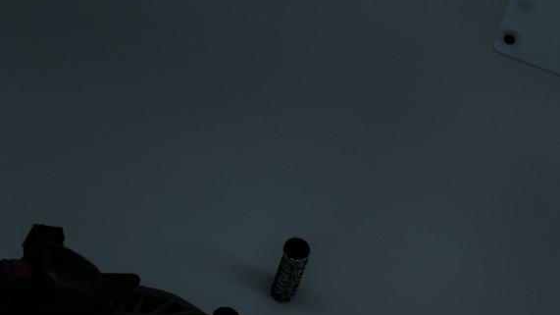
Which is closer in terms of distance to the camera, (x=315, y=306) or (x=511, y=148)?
(x=315, y=306)

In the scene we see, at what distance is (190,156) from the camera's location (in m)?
1.060

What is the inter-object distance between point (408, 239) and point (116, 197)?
0.629 feet

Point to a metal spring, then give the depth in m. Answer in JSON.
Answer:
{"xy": [283, 300], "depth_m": 1.013}

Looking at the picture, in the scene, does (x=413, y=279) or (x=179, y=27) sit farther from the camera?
(x=179, y=27)

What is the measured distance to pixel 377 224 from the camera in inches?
41.59

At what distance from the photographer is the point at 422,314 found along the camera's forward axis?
102.9cm

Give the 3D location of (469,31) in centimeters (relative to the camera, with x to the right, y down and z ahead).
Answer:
(13.4, -8.9, 114.6)

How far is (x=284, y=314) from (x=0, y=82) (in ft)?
0.801

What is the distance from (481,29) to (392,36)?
2.59 inches

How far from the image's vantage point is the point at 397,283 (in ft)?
3.402

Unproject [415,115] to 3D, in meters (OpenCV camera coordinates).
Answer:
(0.092, -0.029, 1.104)

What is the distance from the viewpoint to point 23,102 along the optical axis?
41.75 inches

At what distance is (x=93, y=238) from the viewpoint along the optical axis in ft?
3.343

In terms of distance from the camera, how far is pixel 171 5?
3.667 ft

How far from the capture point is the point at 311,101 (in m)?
1.096

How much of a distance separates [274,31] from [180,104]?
0.091 metres
